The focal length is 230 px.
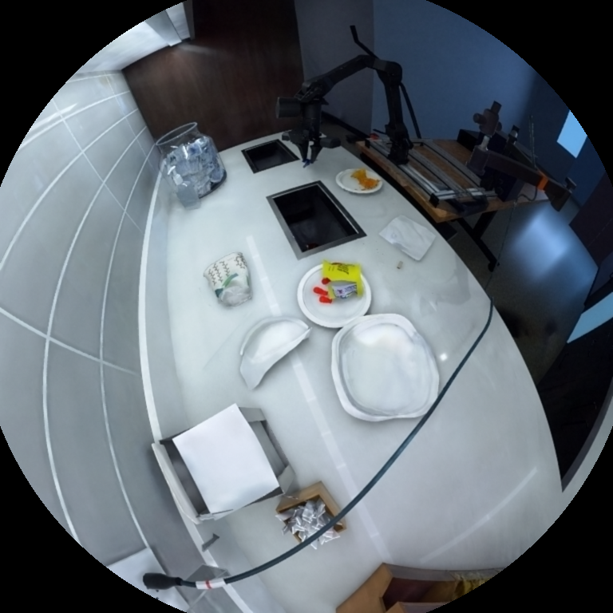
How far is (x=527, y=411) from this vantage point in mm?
299

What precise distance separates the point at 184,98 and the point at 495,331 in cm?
135.8

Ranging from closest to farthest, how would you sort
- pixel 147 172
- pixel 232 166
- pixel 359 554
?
pixel 359 554 < pixel 147 172 < pixel 232 166

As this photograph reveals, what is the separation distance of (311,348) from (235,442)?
224mm

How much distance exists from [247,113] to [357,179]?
0.662 m

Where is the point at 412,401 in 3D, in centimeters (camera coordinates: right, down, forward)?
(19.4, 17.3, 36.0)

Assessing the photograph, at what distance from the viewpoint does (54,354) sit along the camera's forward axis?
0.492ft

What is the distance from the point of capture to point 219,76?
0.549m

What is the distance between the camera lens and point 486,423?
12.37 inches

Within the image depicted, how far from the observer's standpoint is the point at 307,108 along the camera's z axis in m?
0.467

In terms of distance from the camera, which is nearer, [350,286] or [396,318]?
[396,318]

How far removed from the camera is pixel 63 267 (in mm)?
196

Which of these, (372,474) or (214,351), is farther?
(214,351)

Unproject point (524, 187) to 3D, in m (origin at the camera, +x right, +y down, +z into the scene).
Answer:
(1.235, -0.675, 0.721)

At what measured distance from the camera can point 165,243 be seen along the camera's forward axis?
597 mm

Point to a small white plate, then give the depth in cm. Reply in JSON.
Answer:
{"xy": [355, 309], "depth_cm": 44.6}

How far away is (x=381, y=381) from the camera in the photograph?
1.249 ft

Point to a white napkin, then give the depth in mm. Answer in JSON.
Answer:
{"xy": [421, 238], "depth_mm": 516}

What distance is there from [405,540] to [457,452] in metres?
0.206
